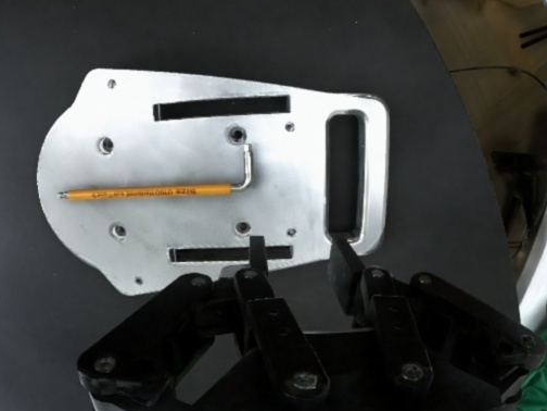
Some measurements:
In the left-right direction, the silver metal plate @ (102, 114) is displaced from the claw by 132 millimeters left.
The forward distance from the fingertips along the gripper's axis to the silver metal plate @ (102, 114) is 91 millimeters.
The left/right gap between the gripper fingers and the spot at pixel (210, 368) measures 59 millimeters left.
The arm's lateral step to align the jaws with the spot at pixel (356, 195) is 65 millimeters right.
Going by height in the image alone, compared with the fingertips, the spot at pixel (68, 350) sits lower.
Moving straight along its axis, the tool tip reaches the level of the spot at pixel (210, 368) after 110 millimeters.
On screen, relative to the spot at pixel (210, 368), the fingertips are higher.
